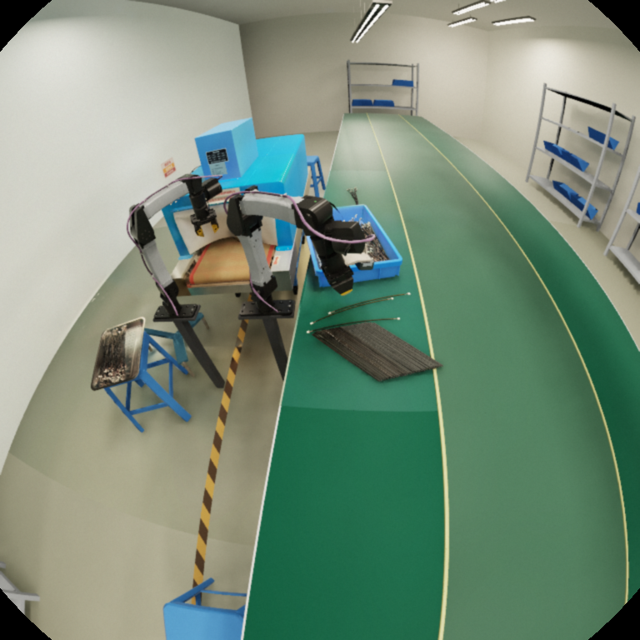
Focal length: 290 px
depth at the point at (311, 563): 414 millimeters
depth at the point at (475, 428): 573 millimeters
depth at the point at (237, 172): 1159 millimeters
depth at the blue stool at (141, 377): 1084 millimeters
